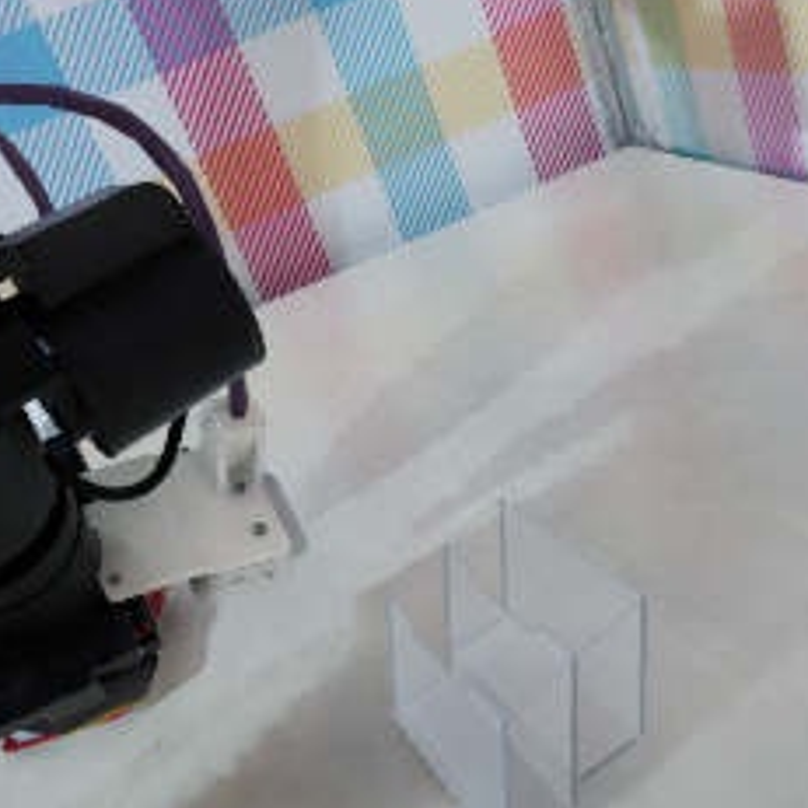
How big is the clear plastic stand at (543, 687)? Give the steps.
Actual size ≈ 11.8 cm
Opposite edges: (437, 549), (621, 790)
Apparent size = √((621 − 437)² + (790 − 549)²) = 303 px
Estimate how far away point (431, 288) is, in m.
0.928
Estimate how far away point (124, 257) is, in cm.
29.5
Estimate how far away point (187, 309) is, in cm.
29.6
